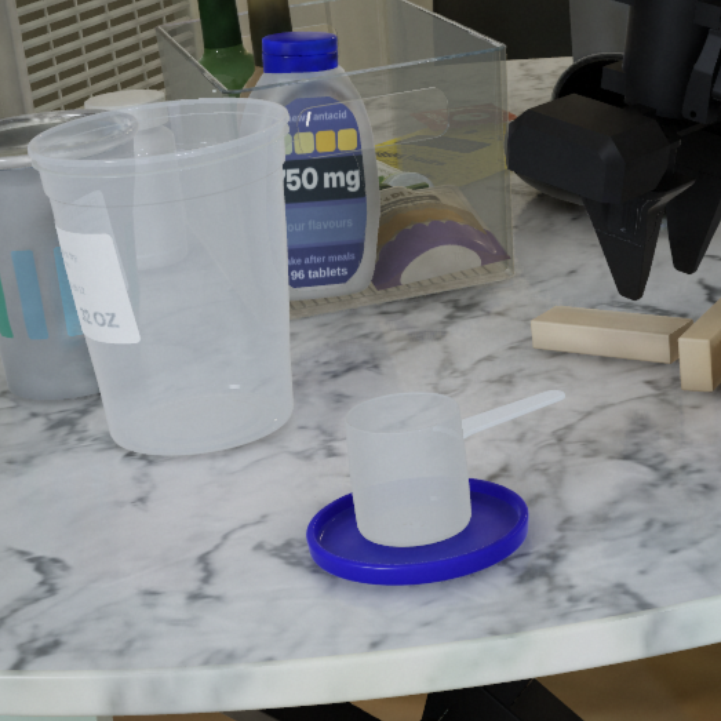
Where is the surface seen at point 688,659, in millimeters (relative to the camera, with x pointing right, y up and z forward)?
(351, -320, 2202)

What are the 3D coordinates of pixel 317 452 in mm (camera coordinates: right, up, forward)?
(-19, -40, 900)

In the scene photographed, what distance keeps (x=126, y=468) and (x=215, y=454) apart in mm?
40

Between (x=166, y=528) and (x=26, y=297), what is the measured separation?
19.2 cm

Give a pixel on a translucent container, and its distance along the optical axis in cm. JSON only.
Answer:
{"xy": [159, 173], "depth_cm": 85.4}

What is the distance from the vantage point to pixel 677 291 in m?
1.057

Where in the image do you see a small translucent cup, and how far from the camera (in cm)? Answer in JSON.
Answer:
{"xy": [415, 488], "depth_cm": 77.4}

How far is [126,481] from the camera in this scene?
2.932 ft

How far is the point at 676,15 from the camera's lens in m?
0.892

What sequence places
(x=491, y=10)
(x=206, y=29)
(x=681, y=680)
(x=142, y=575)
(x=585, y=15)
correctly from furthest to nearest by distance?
(x=491, y=10)
(x=681, y=680)
(x=585, y=15)
(x=206, y=29)
(x=142, y=575)

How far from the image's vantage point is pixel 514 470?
0.855 m

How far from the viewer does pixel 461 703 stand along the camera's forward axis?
1.260m

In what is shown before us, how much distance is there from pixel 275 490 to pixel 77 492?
8.9 centimetres

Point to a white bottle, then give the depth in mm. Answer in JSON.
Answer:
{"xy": [319, 137], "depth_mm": 1057}

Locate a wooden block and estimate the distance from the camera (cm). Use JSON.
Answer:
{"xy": [610, 331], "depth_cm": 96.7}

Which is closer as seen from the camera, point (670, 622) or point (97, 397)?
point (670, 622)

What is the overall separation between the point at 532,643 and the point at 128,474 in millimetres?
252

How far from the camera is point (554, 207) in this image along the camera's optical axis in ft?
4.067

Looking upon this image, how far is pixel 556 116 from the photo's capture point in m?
0.878

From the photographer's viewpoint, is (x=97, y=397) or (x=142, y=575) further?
(x=97, y=397)

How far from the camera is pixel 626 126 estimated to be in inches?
34.33
